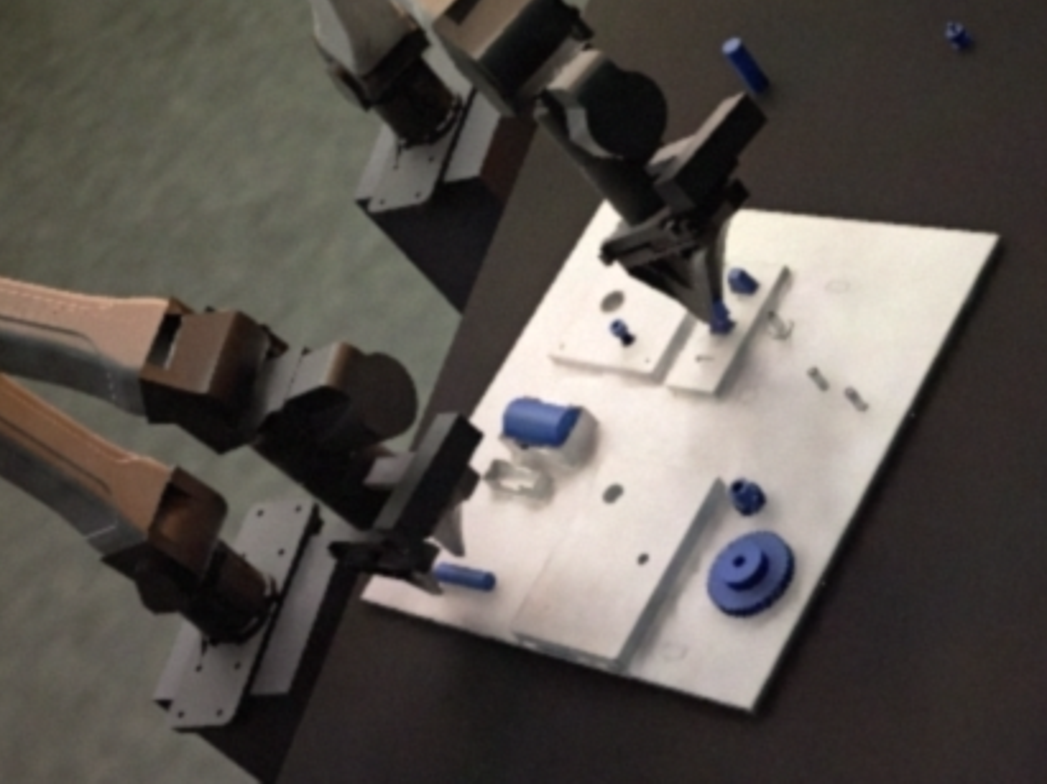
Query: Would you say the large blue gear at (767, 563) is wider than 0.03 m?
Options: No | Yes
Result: Yes
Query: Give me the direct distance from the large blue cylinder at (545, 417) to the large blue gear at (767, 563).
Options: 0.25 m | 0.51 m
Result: 0.25 m
